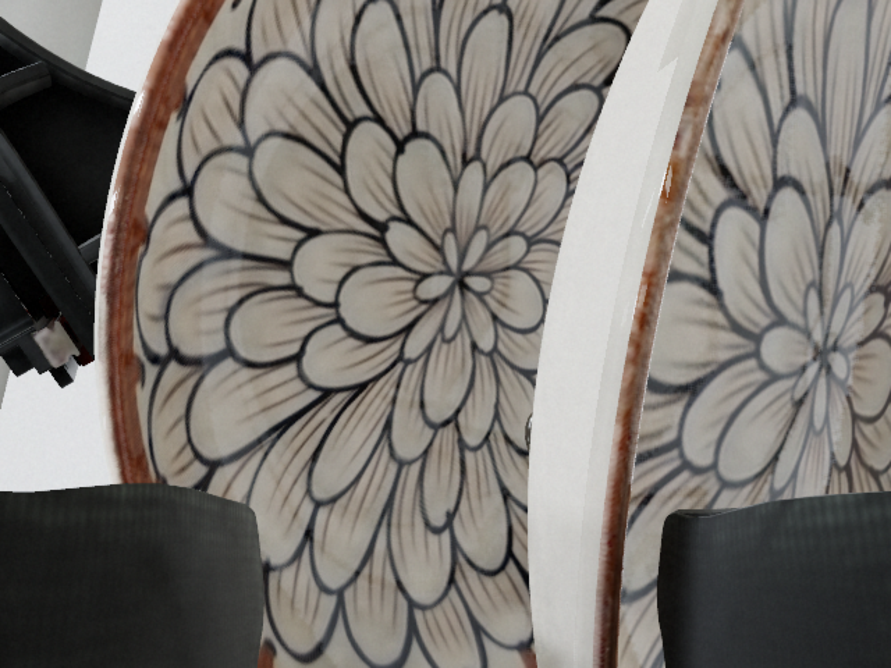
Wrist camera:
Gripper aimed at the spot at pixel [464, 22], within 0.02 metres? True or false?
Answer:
true
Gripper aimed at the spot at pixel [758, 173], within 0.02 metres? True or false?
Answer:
false
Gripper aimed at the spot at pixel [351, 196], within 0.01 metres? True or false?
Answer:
false
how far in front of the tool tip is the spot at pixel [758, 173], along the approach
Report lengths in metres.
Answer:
roughly 0.061 metres
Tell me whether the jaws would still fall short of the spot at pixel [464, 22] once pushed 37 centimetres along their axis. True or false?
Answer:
false
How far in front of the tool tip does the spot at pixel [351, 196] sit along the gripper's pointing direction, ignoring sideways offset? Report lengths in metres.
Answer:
roughly 0.117 metres
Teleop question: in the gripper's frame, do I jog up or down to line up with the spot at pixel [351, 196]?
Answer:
down
